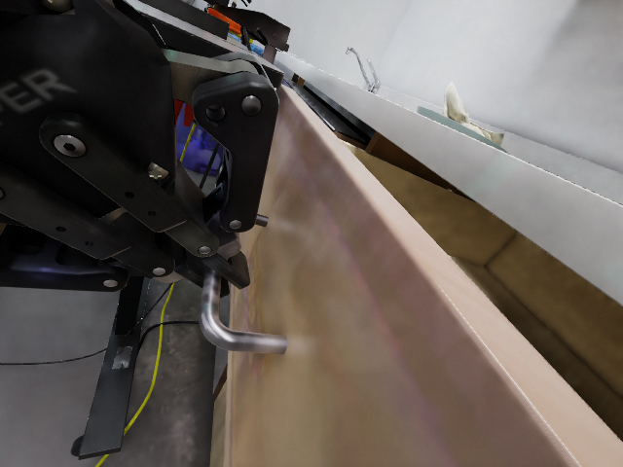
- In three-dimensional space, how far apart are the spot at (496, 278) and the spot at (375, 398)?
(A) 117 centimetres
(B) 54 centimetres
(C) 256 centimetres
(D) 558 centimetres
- (B) 54 centimetres
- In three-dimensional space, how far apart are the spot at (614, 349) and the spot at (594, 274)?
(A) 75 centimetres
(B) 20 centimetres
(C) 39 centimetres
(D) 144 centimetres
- (C) 39 centimetres
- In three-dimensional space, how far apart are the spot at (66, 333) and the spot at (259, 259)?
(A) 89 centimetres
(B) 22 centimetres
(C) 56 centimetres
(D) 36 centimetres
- (A) 89 centimetres
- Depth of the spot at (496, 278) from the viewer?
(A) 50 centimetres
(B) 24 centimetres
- (A) 50 centimetres
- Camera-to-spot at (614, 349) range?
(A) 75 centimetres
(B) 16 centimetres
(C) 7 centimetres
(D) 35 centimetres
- (D) 35 centimetres
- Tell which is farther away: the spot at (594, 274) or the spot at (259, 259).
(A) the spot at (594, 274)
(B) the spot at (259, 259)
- (B) the spot at (259, 259)
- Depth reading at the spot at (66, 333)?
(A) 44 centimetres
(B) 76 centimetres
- (B) 76 centimetres
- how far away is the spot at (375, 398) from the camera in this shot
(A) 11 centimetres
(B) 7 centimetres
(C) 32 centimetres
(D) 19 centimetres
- (B) 7 centimetres
